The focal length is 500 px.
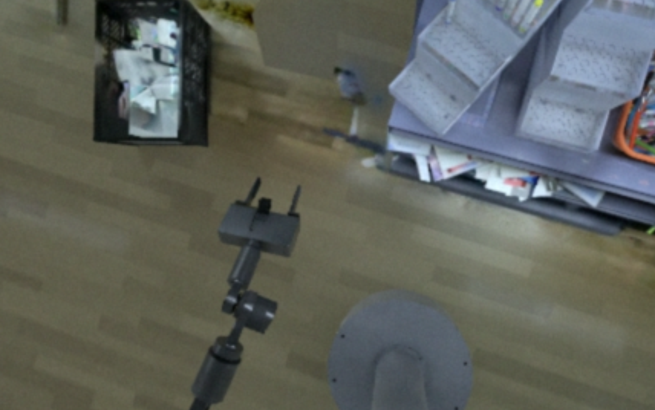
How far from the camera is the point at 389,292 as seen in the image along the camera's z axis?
1.894 m

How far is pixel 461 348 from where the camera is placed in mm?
1715

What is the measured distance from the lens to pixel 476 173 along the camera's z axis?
59.22 inches

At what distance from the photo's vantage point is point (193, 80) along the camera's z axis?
1.961 m

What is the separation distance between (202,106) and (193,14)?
0.354 metres

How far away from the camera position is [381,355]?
68.53 inches

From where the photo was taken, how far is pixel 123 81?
1.992 m

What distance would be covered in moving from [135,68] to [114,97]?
144mm

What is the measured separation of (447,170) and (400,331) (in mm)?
613

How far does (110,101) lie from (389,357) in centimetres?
142.8

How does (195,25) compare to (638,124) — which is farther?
(195,25)

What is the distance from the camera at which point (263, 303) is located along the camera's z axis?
100.7 cm

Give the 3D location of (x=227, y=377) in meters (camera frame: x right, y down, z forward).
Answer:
(-0.202, 0.348, 1.013)

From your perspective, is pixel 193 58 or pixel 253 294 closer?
pixel 253 294

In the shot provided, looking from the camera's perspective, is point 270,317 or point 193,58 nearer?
point 270,317

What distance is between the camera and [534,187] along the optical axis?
146.3 cm

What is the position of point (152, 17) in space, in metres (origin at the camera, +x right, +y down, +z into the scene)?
(-0.703, -0.753, 2.019)
